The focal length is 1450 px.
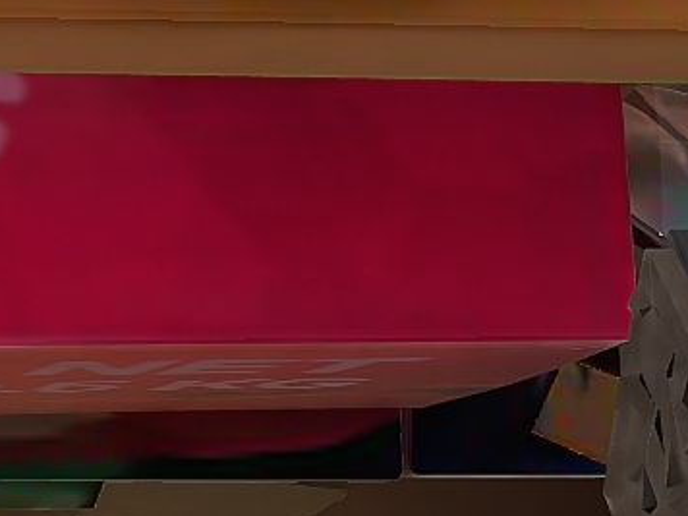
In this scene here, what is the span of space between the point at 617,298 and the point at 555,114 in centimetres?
4.1

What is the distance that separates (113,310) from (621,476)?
0.648ft

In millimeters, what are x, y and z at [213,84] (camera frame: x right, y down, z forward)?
(-28, -38, 312)

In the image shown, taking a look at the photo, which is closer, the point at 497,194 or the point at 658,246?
the point at 497,194

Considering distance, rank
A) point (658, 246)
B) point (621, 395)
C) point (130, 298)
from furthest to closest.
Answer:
1. point (658, 246)
2. point (130, 298)
3. point (621, 395)

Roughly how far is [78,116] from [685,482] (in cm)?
22.6

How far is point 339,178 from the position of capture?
31.0 cm

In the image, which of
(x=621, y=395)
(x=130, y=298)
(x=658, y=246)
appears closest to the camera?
(x=621, y=395)

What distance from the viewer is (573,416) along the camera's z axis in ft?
2.083

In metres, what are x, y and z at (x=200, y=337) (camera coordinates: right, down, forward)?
(-0.030, 0.017, 0.303)

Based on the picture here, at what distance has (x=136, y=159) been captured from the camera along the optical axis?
30.8 centimetres

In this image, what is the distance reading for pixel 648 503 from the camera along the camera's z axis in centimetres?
10.9

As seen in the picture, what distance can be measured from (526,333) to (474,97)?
0.170 ft

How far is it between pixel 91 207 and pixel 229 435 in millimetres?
300

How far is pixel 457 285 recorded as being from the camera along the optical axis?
1.011 feet

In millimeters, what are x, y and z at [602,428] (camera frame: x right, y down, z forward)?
(110, 73, 635)

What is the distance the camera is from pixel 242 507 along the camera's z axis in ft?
3.092

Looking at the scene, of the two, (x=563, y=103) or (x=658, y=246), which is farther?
(x=658, y=246)

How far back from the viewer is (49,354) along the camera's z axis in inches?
12.64

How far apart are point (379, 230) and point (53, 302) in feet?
0.232

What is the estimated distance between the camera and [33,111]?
0.308 m

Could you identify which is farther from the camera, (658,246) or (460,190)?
(658,246)

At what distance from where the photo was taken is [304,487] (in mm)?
947
